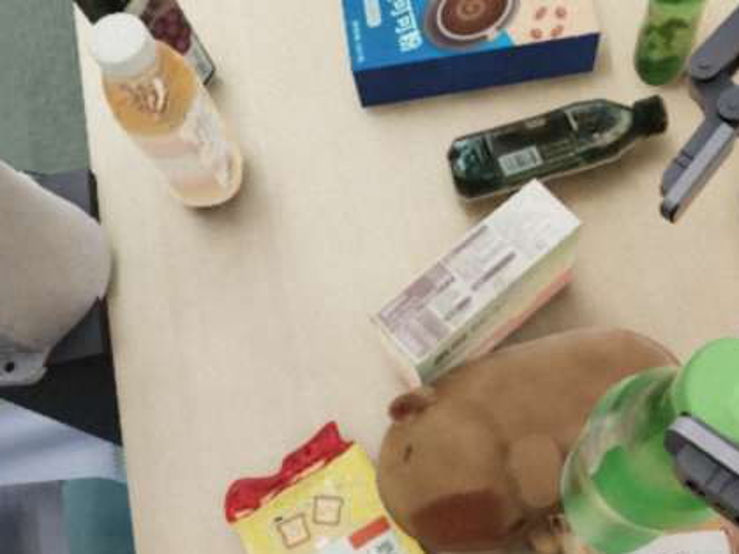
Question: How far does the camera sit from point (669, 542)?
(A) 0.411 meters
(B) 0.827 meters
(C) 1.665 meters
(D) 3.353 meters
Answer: A

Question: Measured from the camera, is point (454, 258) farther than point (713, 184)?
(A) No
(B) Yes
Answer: A

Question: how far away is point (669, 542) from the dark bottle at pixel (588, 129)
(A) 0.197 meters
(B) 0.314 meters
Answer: B

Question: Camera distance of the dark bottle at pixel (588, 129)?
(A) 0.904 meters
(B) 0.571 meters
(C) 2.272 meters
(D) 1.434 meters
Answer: B

